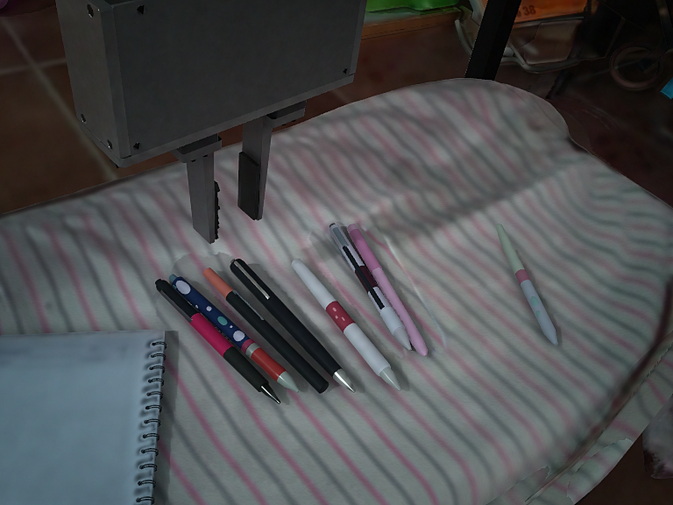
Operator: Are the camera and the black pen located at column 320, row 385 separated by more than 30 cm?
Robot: Yes
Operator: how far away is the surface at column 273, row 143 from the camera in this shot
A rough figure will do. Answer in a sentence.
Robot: The camera is 63 cm from the surface at column 273, row 143.
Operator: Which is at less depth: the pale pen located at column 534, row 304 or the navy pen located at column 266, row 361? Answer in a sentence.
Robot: The navy pen is the nearer one.
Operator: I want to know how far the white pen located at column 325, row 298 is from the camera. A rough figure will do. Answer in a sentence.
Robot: The white pen located at column 325, row 298 sits about 48 cm away.
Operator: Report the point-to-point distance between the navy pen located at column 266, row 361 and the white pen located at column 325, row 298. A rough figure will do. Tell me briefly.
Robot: ~7 cm
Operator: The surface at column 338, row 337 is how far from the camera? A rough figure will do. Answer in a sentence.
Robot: The surface at column 338, row 337 sits about 47 cm away.
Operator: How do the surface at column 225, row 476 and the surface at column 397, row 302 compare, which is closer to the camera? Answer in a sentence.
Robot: The surface at column 225, row 476 is in front.
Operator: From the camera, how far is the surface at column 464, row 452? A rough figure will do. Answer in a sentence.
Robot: The surface at column 464, row 452 sits about 42 cm away.
